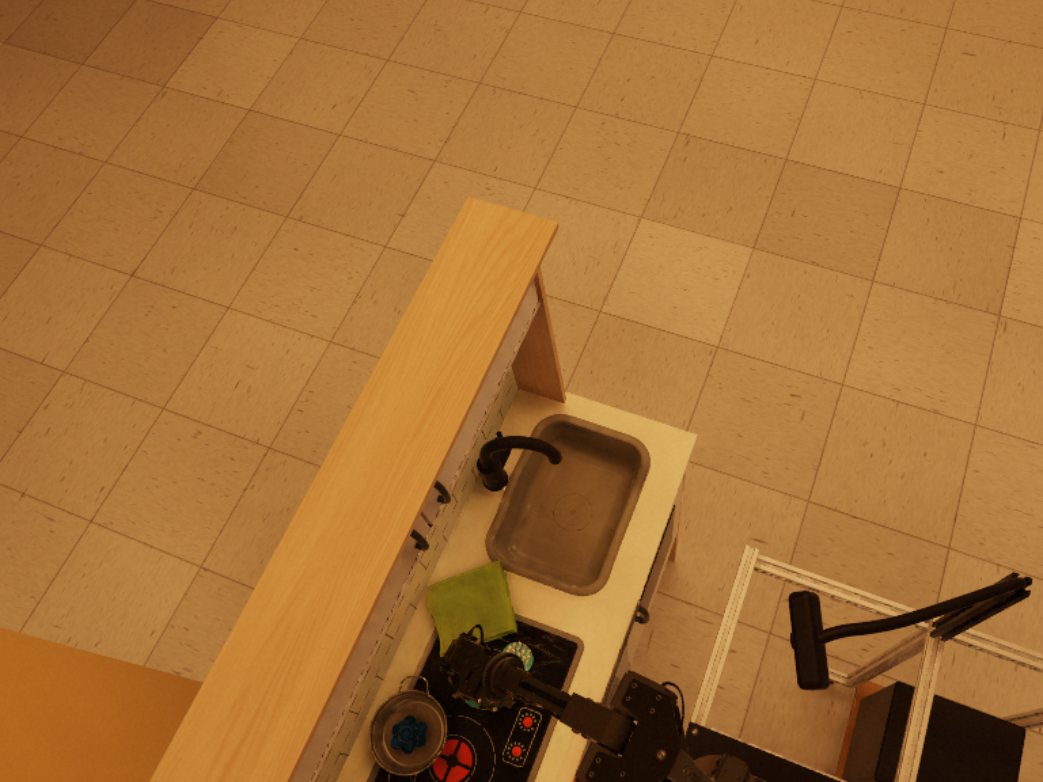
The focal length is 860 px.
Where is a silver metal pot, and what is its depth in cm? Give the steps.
Position in the image: (431, 710)
Endpoints: (380, 706), (437, 757)
Apparent size = sqrt((437 - 380)^2 + (757 - 706)^2) = 76 px
True size: about 9.7 cm
Depth = focal length * true size / apparent size = 860 * 9.7 / 76 = 109.8 cm
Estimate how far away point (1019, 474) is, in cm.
188.8
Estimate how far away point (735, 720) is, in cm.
170.7
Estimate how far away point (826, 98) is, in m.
2.39
